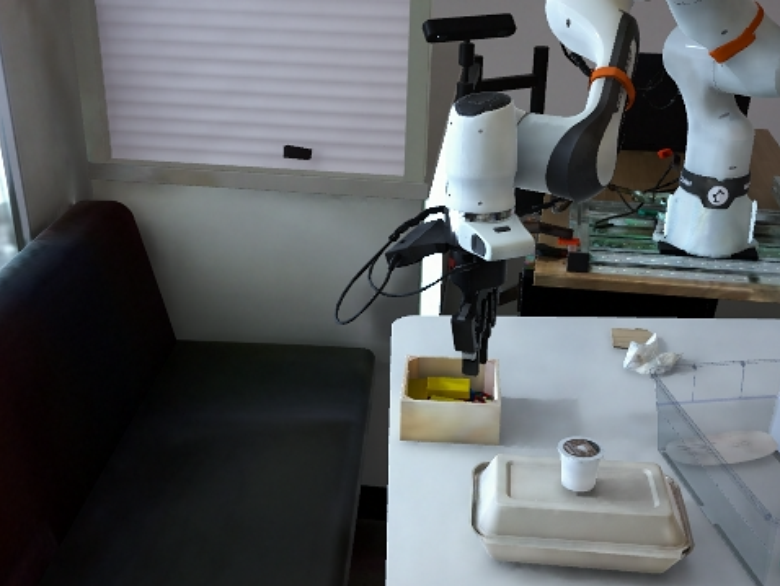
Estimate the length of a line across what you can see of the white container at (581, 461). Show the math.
Real size ≈ 5.9 cm
Opposite edges: (581, 437), (581, 491)
Apparent size = 491 − 437 = 54 px
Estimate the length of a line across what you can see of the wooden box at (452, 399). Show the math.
Real size ≈ 13.3 cm
Opposite edges: (399, 397), (500, 402)
Apparent size = √((500 − 399)² + (402 − 397)²) = 101 px
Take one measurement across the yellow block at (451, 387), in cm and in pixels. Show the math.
Real size ≈ 5.9 cm
Opposite edges: (427, 387), (469, 387)
Apparent size = 469 − 427 = 42 px
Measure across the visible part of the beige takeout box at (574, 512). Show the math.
Real size ≈ 24.1 cm
Opposite edges: (468, 507), (688, 519)
Apparent size = √((688 − 468)² + (519 − 507)²) = 220 px
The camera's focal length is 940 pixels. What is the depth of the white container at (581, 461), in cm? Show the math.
Depth = focal length × real size ÷ apparent size = 940 × 5.9 ÷ 54 = 102.7 cm
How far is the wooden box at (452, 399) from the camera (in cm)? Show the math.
Depth = focal length × real size ÷ apparent size = 940 × 13.3 ÷ 101 = 123.8 cm
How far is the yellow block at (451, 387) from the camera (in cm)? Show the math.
Depth = focal length × real size ÷ apparent size = 940 × 5.9 ÷ 42 = 132.0 cm
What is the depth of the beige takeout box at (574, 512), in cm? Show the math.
Depth = focal length × real size ÷ apparent size = 940 × 24.1 ÷ 220 = 103.0 cm
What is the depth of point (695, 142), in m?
1.63
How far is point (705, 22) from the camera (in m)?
1.46
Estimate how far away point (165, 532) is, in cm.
148.8
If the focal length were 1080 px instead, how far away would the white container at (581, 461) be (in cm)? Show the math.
Depth = focal length × real size ÷ apparent size = 1080 × 5.9 ÷ 54 = 118.0 cm
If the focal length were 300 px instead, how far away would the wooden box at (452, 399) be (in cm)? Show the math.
Depth = focal length × real size ÷ apparent size = 300 × 13.3 ÷ 101 = 39.5 cm
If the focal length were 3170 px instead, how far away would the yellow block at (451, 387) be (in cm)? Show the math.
Depth = focal length × real size ÷ apparent size = 3170 × 5.9 ÷ 42 = 445.3 cm
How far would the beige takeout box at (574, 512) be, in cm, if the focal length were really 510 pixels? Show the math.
Depth = focal length × real size ÷ apparent size = 510 × 24.1 ÷ 220 = 55.9 cm
